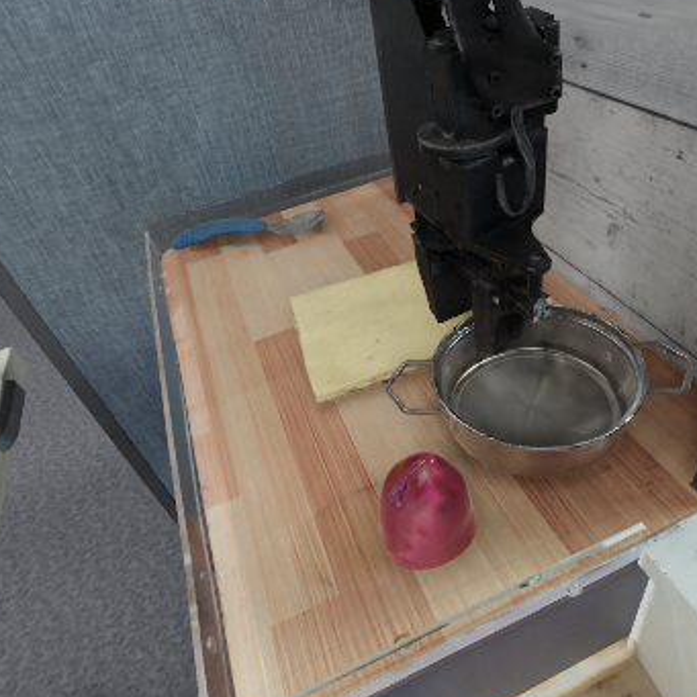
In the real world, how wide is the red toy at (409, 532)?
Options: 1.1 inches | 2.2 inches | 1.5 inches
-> 1.5 inches
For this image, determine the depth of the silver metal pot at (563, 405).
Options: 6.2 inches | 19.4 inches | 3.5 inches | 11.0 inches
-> 11.0 inches
